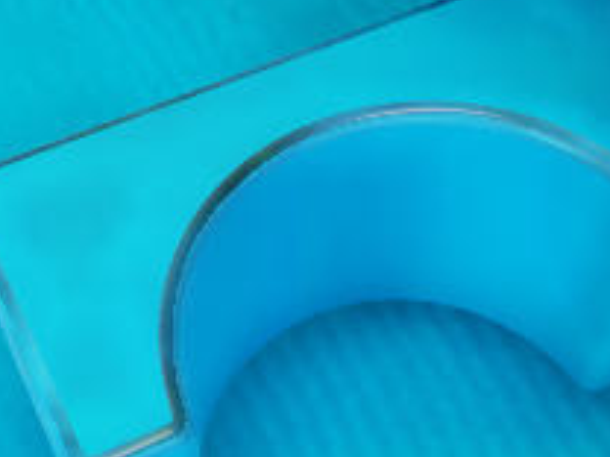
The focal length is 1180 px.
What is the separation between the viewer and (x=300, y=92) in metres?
0.100

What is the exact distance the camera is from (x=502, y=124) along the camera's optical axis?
9.9cm

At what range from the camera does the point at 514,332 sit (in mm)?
122

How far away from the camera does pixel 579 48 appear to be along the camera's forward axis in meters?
0.104

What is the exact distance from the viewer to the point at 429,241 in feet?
0.375

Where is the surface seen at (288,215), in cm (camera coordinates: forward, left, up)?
(10.4, 0.1, 0.1)

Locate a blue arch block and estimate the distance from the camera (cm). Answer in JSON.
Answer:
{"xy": [438, 194], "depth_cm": 10.8}

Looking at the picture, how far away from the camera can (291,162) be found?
98 mm

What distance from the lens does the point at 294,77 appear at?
0.101 m

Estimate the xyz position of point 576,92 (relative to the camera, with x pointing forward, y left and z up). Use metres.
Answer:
(0.101, -0.022, 0.011)

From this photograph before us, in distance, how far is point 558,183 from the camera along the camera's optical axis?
10.2cm
